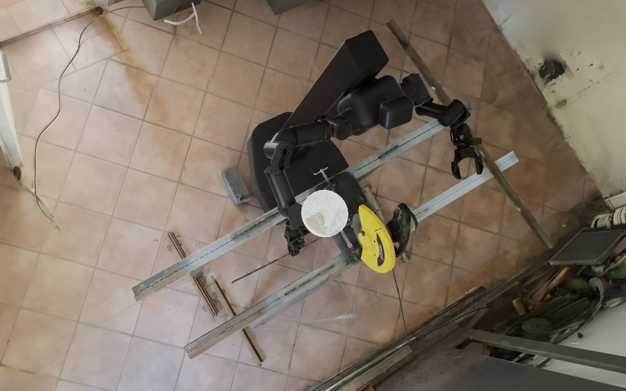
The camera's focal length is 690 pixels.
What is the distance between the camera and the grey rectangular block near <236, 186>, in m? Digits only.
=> 4.11
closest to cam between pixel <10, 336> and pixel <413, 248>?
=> pixel <10, 336>
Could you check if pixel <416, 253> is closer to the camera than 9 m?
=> yes
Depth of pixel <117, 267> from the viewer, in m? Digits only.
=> 3.87
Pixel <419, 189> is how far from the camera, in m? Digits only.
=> 4.56
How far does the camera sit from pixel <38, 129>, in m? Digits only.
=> 3.94
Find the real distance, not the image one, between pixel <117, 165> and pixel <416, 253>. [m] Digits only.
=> 1.94
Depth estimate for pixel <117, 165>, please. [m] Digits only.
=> 4.02
